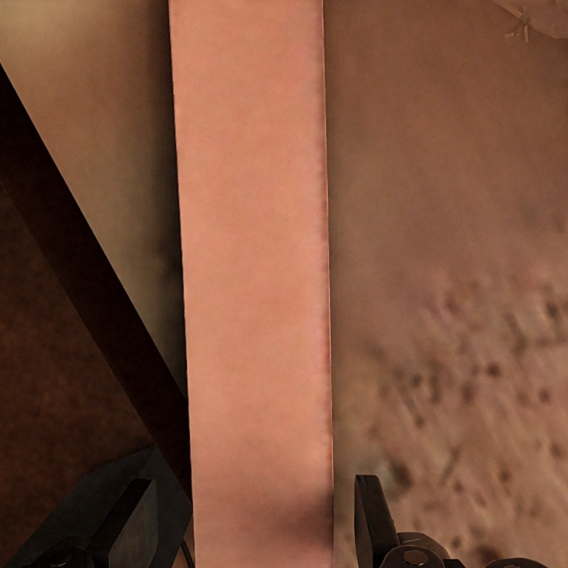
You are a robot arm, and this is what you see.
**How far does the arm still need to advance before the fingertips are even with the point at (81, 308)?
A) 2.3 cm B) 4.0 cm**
B

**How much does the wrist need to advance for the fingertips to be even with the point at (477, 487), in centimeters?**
0.5 cm

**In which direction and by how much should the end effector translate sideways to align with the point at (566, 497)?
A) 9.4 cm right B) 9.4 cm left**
A

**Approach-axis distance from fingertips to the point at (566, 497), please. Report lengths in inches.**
0.2 in

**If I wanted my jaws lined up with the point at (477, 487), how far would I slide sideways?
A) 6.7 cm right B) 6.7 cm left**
A

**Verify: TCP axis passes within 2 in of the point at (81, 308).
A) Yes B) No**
B

